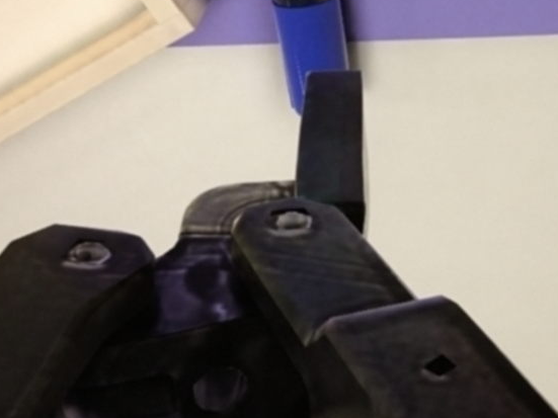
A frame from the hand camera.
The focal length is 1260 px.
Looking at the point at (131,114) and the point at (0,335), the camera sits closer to the point at (0,335).
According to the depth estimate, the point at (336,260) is 11.4 centimetres from the camera.
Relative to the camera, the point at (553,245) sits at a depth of 39.1 centimetres.
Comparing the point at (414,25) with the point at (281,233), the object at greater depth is the point at (414,25).
